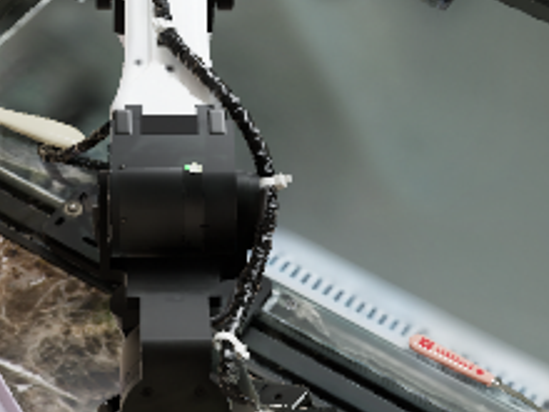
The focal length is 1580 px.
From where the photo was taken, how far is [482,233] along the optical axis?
4.657 ft

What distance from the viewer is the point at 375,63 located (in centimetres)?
155.1

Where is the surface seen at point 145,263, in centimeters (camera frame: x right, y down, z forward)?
(-7.0, 3.1, 85.8)

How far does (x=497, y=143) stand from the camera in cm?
149.3

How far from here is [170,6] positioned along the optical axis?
0.905m

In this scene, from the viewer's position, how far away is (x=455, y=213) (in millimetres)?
1432

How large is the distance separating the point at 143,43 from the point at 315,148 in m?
0.595

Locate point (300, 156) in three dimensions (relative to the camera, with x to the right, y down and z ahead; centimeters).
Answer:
(2.4, -4.6, 146.4)

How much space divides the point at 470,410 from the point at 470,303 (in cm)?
11.1

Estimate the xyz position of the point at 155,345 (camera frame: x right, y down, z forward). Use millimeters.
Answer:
(-59, 69, 784)

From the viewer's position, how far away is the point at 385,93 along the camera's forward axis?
5.004ft

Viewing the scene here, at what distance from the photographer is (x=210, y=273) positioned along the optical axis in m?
0.850

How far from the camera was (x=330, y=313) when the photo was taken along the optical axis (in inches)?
53.11

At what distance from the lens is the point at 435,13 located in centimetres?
160.4
